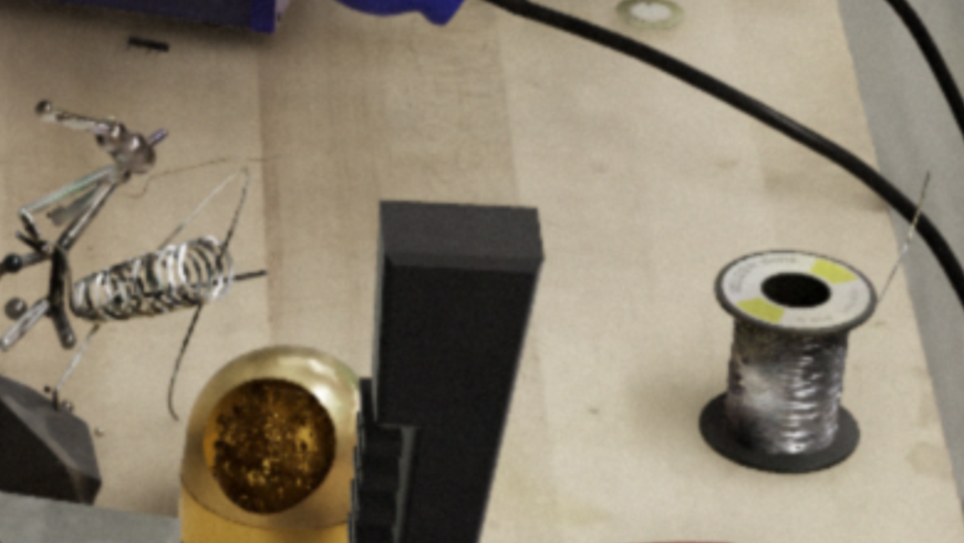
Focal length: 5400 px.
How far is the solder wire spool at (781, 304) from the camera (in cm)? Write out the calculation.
Physical size ≈ 5.1 cm
Endpoints: (714, 287), (859, 325)
Size in the image = √((859 - 714)² + (325 - 287)²) = 150 px
Depth = focal length × physical size / size in the image = 5400 × 5.1 / 150 = 183.6 cm
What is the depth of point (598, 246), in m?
1.935
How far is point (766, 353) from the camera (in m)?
1.800
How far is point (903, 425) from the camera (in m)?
1.845
